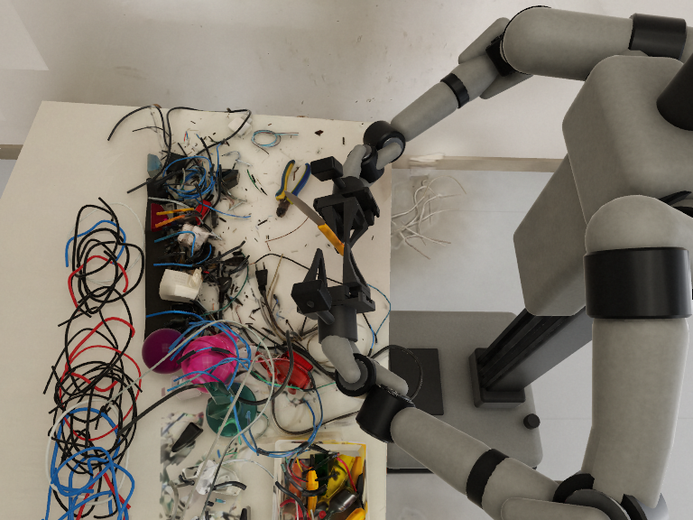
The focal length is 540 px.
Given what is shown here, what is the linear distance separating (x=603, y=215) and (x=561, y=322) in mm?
607

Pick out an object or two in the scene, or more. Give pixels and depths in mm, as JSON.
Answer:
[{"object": "thick black cable", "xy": [132, 422], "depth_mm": 886}, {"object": "knife", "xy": [330, 237], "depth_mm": 826}, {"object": "white electrical adapter", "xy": [175, 282], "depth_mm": 986}, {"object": "power cord", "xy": [261, 277], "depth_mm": 1056}]

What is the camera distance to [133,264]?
105.8cm

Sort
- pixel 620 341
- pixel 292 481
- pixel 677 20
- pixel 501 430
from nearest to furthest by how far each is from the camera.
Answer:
pixel 620 341 → pixel 677 20 → pixel 292 481 → pixel 501 430

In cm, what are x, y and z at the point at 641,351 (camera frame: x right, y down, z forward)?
(25.6, 8.0, 46.5)

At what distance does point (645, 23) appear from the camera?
2.170 ft

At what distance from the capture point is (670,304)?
0.458 meters

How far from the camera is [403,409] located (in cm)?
68.0

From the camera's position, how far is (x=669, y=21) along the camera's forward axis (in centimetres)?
66.1

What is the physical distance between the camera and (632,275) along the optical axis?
466mm

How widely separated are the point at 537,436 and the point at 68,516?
1212 mm

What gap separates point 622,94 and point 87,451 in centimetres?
94.1

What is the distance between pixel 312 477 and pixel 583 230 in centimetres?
56.4

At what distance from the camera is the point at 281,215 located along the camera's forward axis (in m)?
1.126

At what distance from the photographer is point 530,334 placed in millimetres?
1202

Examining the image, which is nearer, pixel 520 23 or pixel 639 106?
pixel 639 106

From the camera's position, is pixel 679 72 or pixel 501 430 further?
pixel 501 430

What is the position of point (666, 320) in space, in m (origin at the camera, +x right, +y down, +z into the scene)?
(0.277, 0.052, 0.464)
